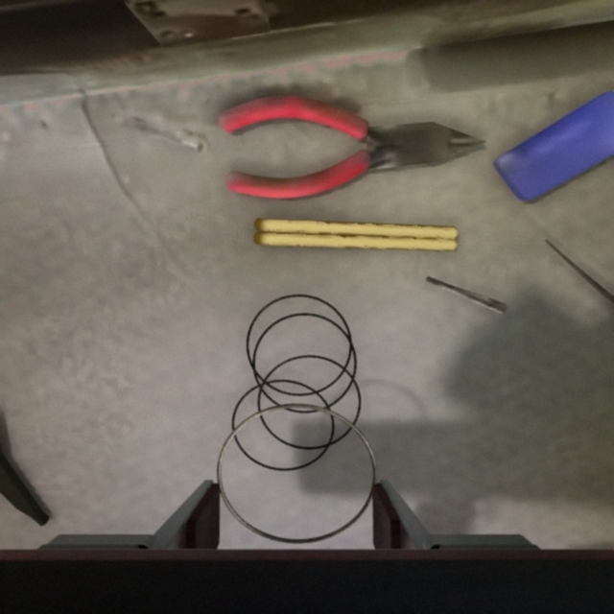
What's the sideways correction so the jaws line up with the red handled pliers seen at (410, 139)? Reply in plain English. 57 mm to the right, more or less.
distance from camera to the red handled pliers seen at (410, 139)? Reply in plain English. Somewhere near 247 mm.
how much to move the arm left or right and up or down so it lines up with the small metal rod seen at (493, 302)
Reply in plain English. It needs 107 mm to the right and 89 mm up.
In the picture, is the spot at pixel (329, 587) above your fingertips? No.
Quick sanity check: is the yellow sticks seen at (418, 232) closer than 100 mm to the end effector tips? no
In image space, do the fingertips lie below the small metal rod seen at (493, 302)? Yes.
